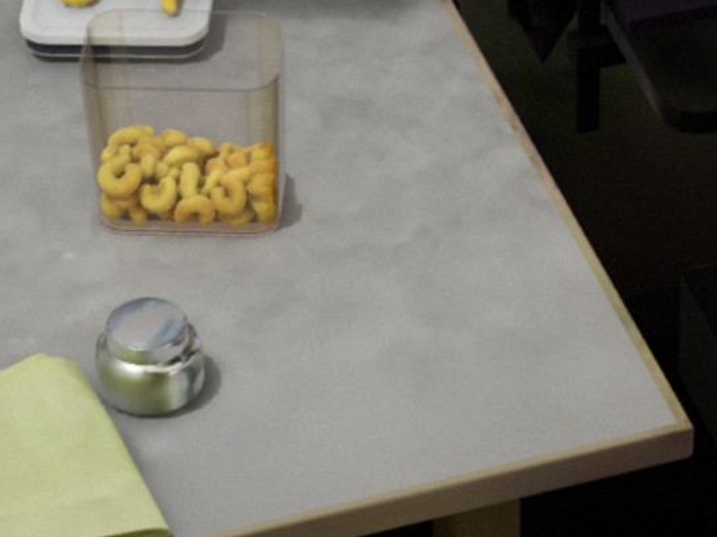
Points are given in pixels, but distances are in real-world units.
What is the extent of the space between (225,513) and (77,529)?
0.11 m

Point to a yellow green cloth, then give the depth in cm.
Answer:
(23, 433), 279.9 cm

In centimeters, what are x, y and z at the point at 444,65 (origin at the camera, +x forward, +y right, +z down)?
(317.4, 7.2, -17.1)

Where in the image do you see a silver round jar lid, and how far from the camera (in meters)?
(130, 333), 2.829 meters

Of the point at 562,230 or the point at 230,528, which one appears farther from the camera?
the point at 562,230

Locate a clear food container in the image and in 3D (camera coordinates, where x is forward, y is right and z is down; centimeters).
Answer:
[218,112], at (292.2, -10.9, -12.1)

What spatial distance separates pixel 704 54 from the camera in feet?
10.48

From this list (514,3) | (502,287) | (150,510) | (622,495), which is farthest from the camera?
(622,495)

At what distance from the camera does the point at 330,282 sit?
296.2 cm

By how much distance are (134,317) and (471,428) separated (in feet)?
0.88

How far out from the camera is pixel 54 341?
2917mm

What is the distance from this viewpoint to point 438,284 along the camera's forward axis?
116.35 inches

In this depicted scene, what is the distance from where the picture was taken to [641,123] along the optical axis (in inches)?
170.63

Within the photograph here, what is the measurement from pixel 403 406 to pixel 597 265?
0.729 ft

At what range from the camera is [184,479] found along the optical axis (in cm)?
279.2

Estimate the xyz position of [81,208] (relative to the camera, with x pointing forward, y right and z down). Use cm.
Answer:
(304.1, -22.3, -4.8)

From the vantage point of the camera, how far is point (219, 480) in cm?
279.0

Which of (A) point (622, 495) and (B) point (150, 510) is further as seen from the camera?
(A) point (622, 495)

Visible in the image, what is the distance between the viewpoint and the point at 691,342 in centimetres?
376.2

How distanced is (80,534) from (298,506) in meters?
0.17
